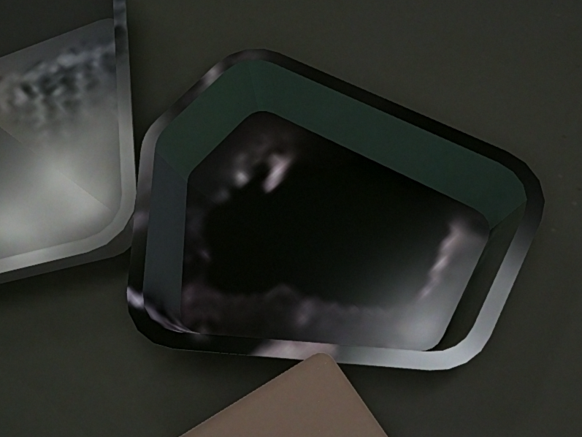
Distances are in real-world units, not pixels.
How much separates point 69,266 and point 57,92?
0.275 feet

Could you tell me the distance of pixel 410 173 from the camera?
0.205 m

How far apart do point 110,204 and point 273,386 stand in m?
0.106

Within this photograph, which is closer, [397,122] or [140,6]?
[397,122]

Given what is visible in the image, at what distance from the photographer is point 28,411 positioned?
185 millimetres

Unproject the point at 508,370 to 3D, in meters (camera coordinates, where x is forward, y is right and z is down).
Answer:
(0.177, 0.068, 0.047)

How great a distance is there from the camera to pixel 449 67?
0.744 feet

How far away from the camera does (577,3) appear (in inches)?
9.21

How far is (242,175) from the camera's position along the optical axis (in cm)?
21.3

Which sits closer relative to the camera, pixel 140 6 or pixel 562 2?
pixel 562 2

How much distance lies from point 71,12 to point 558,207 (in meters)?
0.218

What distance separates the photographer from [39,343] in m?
0.194

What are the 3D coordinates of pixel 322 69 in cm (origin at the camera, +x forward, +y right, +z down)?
(23.3, 1.3, -6.2)

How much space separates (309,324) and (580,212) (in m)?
0.101

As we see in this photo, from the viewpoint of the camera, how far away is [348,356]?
0.516ft

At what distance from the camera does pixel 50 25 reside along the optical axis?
250 millimetres

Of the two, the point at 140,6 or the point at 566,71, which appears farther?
the point at 140,6
